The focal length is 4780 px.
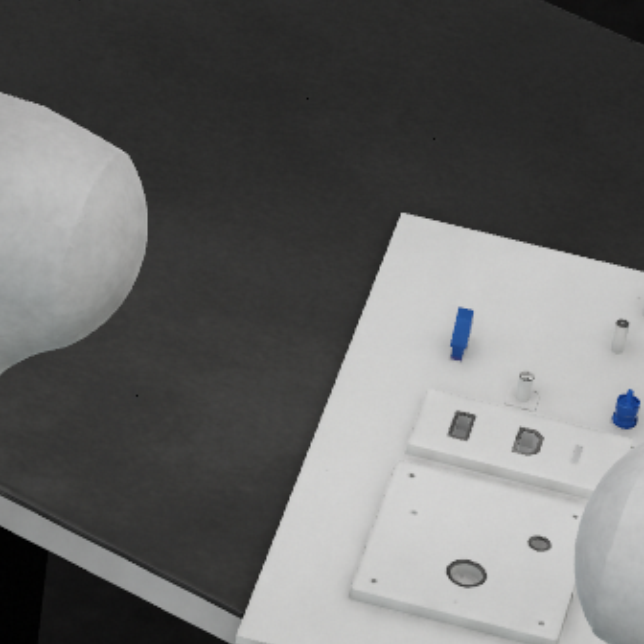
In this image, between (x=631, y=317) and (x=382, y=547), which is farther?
(x=631, y=317)

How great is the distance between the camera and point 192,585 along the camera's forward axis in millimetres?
2495

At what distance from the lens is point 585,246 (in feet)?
9.070

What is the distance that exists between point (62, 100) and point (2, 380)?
0.263 meters

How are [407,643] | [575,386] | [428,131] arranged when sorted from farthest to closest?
[428,131]
[575,386]
[407,643]

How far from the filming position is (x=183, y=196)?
9.038 ft

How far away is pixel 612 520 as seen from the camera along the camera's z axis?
6.596 ft

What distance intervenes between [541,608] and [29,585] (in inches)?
26.18

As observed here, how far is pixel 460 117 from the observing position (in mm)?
2848

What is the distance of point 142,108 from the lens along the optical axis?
281.7 cm

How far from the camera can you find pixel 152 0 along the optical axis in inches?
114.30

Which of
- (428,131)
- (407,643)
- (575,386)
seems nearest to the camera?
(407,643)

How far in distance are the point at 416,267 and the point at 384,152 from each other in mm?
116

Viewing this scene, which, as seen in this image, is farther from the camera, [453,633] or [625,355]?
[625,355]

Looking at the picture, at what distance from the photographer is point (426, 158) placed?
2.813m

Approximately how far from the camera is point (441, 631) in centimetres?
248.2

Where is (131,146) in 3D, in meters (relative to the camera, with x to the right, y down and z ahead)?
(-0.111, -0.102, 2.786)

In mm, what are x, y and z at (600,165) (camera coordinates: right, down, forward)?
(165, -93, 2828)

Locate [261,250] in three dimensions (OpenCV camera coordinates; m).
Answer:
(-0.034, -0.041, 2.724)

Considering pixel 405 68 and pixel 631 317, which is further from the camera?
pixel 405 68

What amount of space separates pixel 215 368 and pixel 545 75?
366 mm

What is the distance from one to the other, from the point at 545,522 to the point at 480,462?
0.056 m

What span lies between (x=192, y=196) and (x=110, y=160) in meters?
0.617
